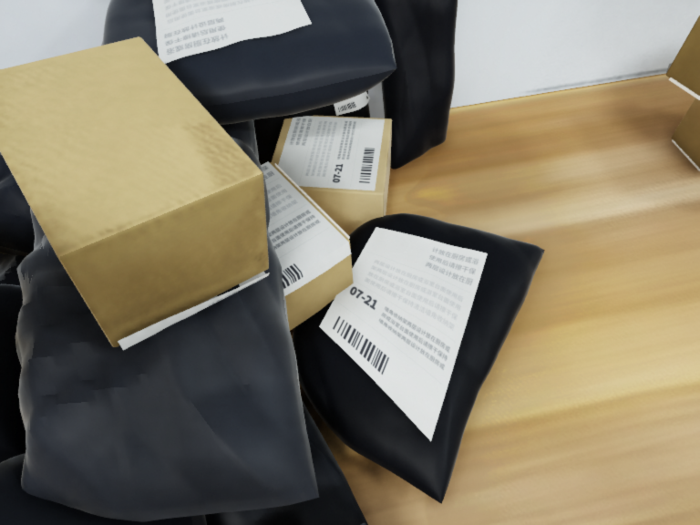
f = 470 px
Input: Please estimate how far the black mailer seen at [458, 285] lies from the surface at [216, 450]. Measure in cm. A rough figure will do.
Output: Just about 23 centimetres.
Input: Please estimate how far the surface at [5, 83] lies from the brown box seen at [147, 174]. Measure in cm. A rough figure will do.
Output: Just about 10 centimetres.
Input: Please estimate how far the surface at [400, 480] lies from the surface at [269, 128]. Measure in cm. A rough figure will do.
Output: Just about 35 centimetres.
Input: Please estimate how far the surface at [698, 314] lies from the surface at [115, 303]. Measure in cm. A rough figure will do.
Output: Just about 46 centimetres.
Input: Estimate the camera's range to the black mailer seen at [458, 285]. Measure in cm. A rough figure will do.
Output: Roughly 39 centimetres.
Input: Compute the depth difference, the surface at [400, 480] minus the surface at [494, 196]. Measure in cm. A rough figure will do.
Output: Around -15 centimetres, I think.
